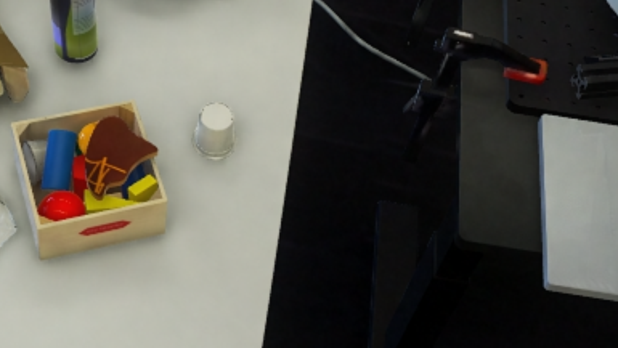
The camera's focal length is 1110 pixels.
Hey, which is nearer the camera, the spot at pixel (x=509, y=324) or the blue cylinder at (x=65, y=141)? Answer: The blue cylinder at (x=65, y=141).
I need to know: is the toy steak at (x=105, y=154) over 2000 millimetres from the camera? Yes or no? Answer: No.
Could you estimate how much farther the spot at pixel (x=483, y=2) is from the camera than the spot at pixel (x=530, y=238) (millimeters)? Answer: 161 millimetres.
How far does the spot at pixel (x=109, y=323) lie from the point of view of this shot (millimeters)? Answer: 1077 millimetres.
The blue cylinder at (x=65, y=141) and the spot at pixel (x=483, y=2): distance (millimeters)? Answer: 463 millimetres.
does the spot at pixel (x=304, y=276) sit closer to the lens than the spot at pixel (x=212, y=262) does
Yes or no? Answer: No.
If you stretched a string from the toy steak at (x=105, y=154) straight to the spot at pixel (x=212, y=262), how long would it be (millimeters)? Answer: 156 millimetres.
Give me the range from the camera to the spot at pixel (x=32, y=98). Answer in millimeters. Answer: 1214 millimetres.
